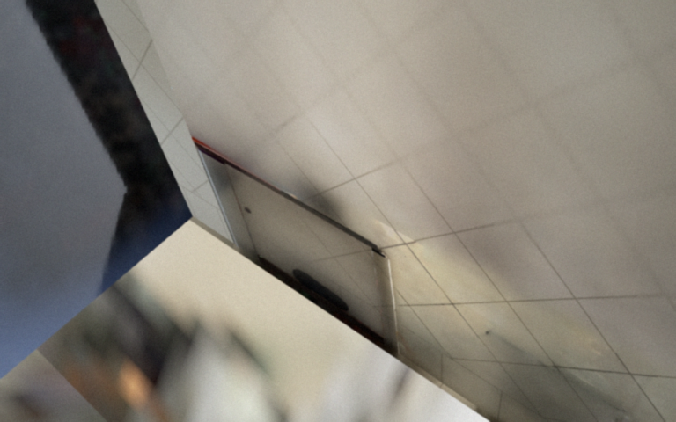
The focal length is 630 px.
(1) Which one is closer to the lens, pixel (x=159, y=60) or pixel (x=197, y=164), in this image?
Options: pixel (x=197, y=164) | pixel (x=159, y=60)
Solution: pixel (x=159, y=60)
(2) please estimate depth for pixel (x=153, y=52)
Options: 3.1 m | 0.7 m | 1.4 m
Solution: 3.1 m
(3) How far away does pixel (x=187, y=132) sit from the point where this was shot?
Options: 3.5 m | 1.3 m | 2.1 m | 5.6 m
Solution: 3.5 m
